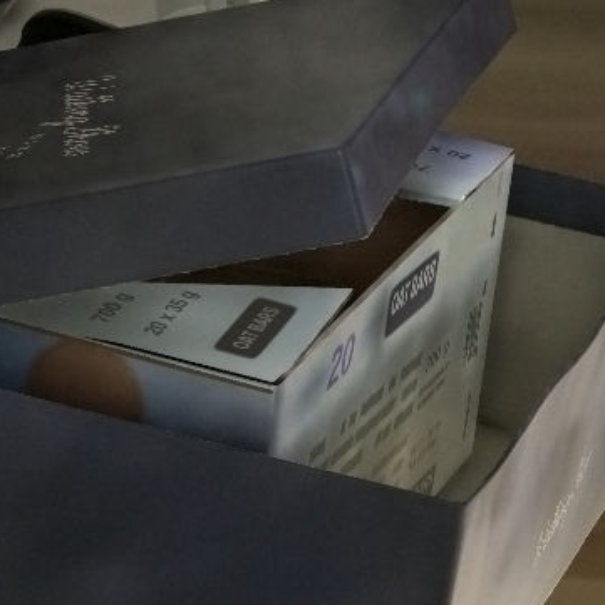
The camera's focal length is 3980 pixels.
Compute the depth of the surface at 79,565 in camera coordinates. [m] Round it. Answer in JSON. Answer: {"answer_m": 1.4}
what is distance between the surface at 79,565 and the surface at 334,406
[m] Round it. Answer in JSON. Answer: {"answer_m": 0.1}
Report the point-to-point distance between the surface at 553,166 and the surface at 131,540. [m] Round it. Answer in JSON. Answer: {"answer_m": 2.3}
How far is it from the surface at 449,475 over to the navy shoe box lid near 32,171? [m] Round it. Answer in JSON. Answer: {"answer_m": 0.3}
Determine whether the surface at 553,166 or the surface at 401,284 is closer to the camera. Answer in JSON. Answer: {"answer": "surface at 401,284"}
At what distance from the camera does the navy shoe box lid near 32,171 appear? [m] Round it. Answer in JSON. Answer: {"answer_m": 1.4}
